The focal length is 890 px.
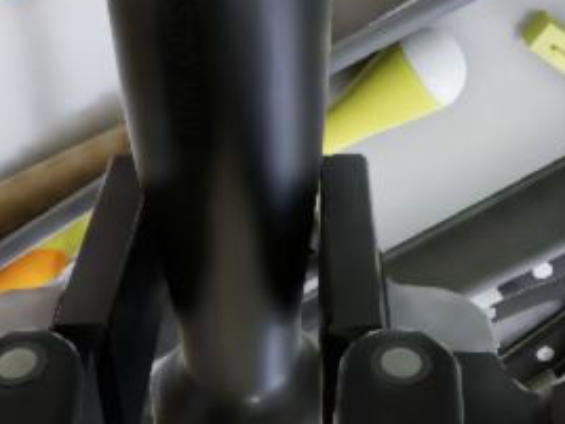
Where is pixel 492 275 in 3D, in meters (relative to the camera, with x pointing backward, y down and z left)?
(-0.336, 0.024, -0.079)

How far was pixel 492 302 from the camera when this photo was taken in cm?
35.5

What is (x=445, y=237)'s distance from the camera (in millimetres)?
355

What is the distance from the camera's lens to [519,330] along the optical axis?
0.390 meters

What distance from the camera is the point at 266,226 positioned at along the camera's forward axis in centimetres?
10.7

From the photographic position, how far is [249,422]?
0.127m

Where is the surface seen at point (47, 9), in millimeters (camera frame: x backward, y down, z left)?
(-319, -73, 85)

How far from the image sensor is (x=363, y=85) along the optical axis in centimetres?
29.9

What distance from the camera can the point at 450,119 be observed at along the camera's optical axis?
330 millimetres

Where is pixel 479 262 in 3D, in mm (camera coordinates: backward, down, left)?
(-341, 19, -76)

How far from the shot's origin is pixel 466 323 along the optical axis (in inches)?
3.88

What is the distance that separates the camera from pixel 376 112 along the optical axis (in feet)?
0.981
